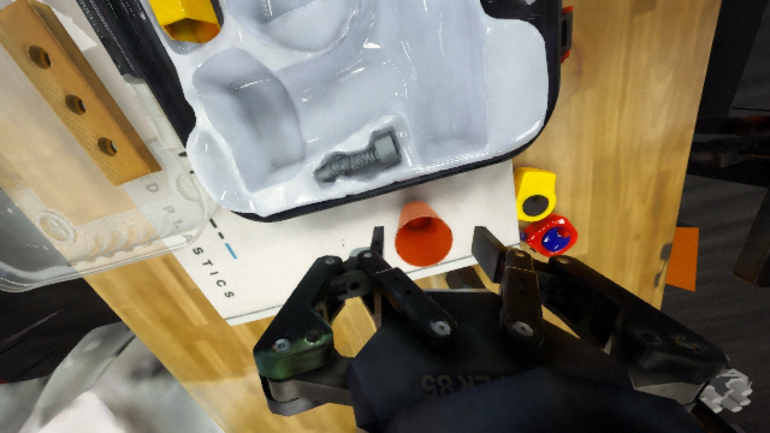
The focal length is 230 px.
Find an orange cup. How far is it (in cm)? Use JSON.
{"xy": [430, 244], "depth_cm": 18.9}
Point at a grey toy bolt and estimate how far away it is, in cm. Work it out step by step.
Position in the image: (380, 147)
Edge pixels: (318, 176), (395, 145)
Size in pixels = √((395 - 318)² + (176 - 145)²) = 83 px
True size ≈ 5.2 cm
Distance from the camera = focal length · true size / size in pixels = 230 · 5.2 / 83 = 14.4 cm
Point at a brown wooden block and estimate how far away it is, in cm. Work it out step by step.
Position in the image: (54, 81)
Edge pixels: (53, 109), (98, 78)
Size in pixels = √((98 - 53)² + (109 - 78)²) = 55 px
True size ≈ 4.1 cm
Distance from the camera = focal length · true size / size in pixels = 230 · 4.1 / 55 = 17.1 cm
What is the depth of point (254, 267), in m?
0.232
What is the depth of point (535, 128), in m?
0.125
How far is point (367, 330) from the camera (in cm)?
41.5
